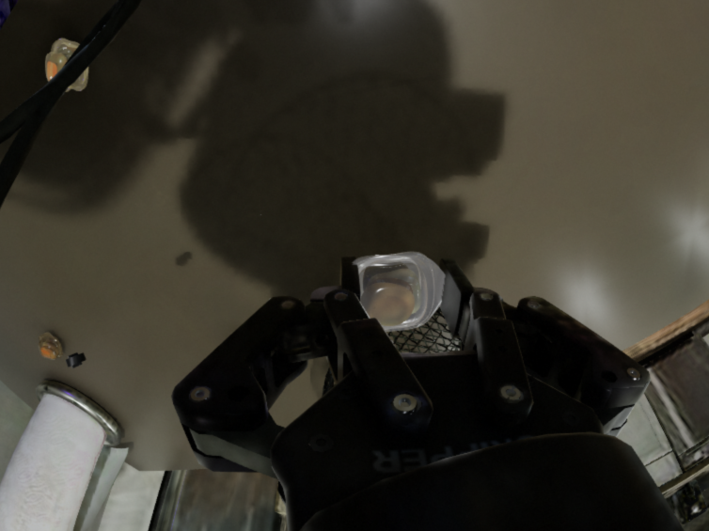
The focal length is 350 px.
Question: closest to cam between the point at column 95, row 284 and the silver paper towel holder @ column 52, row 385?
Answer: The point at column 95, row 284 is nearer.

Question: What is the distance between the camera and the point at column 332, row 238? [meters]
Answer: Around 0.265 m.

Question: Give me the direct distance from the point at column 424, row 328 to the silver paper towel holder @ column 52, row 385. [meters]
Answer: Looks like 0.569 m.

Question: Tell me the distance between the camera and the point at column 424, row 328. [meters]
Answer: Depth: 0.320 m.

